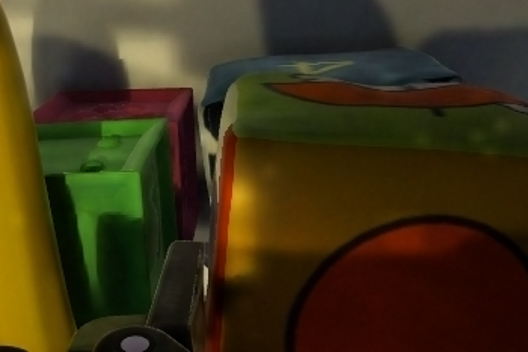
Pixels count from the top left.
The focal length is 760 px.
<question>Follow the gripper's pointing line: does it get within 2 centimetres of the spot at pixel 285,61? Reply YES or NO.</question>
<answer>NO</answer>
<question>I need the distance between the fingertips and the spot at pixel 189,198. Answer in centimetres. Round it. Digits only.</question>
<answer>14</answer>
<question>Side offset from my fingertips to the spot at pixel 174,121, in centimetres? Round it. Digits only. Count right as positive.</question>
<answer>-6</answer>
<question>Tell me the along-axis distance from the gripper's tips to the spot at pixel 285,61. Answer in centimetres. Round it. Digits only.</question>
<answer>11</answer>
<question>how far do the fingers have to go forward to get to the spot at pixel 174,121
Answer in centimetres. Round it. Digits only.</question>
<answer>8</answer>
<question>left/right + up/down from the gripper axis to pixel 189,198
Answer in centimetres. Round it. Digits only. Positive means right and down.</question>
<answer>[-6, 3]</answer>
